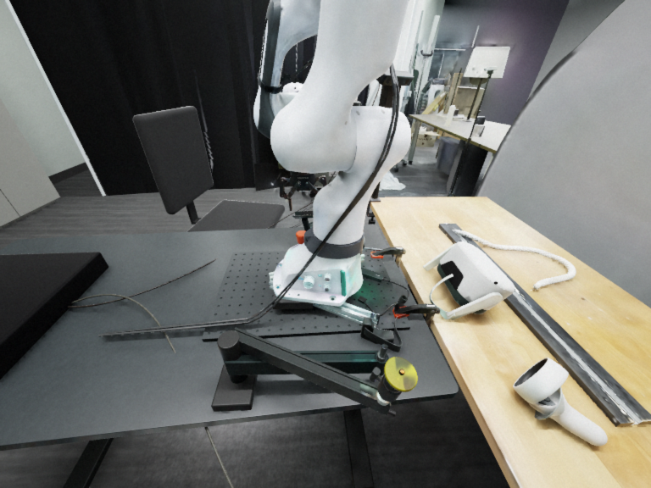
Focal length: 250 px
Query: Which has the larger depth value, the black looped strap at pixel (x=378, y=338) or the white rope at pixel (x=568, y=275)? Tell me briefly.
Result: The white rope, I'd say.
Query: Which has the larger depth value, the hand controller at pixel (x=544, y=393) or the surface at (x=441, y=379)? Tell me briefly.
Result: The surface at (x=441, y=379), I'd say.
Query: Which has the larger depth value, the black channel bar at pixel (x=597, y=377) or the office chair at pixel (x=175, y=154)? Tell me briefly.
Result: The office chair, I'd say.
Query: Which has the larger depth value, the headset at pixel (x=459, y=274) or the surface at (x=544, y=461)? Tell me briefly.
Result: The headset at pixel (x=459, y=274), I'd say.
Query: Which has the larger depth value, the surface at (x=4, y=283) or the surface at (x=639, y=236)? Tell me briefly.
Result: The surface at (x=639, y=236), I'd say.
